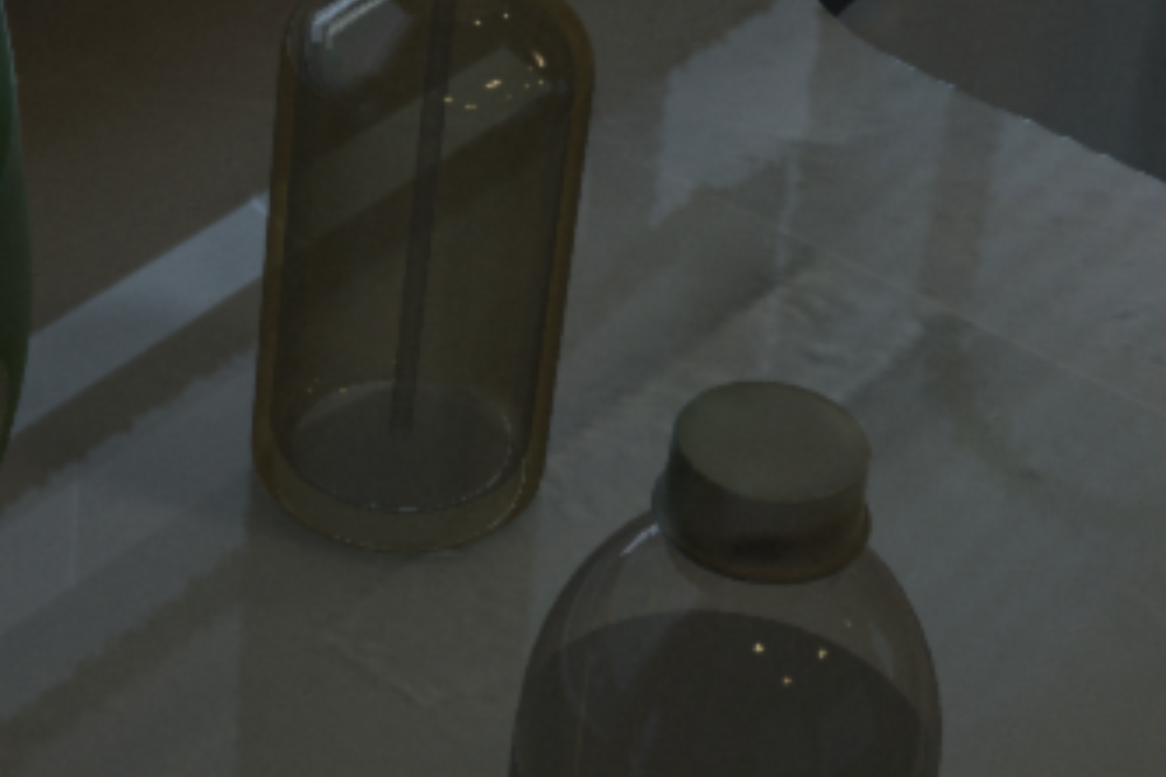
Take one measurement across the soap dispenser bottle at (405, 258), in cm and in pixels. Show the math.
True span ≈ 6.7 cm
Opposite edges: (266, 244), (570, 276)
Span in pixels = √((570 − 266)² + (276 − 244)²) = 306 px
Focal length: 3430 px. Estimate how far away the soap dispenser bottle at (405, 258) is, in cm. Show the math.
Depth = focal length × true span ÷ span in pixels = 3430 × 6.7 ÷ 306 = 75.1 cm
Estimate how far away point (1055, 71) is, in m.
1.199
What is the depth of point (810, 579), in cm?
48.5
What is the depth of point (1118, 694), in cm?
75.8
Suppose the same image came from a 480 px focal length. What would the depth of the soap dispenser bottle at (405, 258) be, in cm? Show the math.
Depth = focal length × true span ÷ span in pixels = 480 × 6.7 ÷ 306 = 10.5 cm
